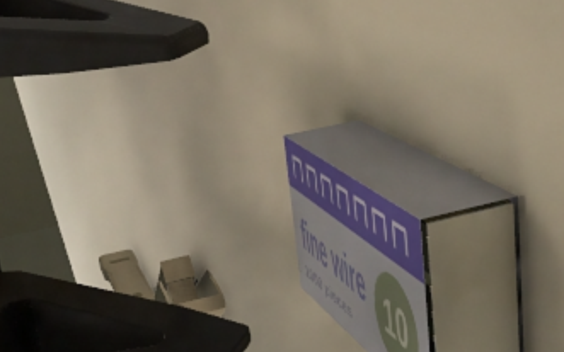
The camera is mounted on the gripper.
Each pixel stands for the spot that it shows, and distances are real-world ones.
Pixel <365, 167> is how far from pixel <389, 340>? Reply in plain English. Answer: I'd say 2.5 cm.
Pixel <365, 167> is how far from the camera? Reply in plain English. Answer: The camera is 14.8 cm from pixel <365, 167>.
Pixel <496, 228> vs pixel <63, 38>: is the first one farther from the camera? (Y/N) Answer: N
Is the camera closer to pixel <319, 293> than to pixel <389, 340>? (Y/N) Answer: N
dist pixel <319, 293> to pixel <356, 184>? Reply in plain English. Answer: The distance is about 3.3 cm.
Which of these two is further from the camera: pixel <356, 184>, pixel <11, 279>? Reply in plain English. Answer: Pixel <11, 279>, I'd say.
